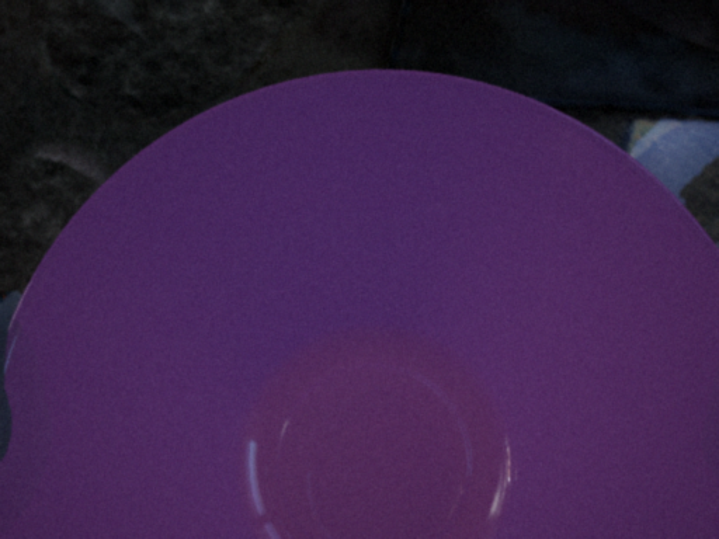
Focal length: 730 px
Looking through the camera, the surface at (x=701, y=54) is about 0.31m away.
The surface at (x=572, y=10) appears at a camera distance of 0.32m.
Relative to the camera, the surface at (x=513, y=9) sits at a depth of 0.32m.
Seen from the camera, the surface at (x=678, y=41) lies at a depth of 0.31m.
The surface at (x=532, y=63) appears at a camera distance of 0.32m.
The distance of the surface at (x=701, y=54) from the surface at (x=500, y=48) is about 0.09m.
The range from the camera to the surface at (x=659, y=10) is 0.30m.
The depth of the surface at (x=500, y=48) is 0.32m.
